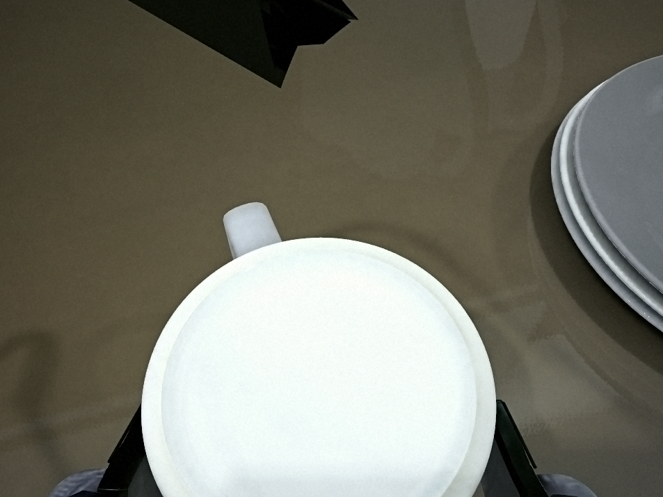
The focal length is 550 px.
Operator: State how much farther from the camera the point at (x=572, y=95) is than the white mug seen at (x=263, y=350).
Robot: 19.9 centimeters
Operator: How far into the scene is the point at (x=218, y=112), counting from the camera?
Robot: 32.3 centimeters
Operator: For this image, determine the depth of the point at (x=408, y=141).
Robot: 30.9 centimeters
Operator: From the viewpoint of this shot, is the point at (x=171, y=484) under 20 centimeters away? Return a boolean.
Robot: True
Operator: The point at (x=124, y=365) — depth?
Robot: 23.2 centimeters
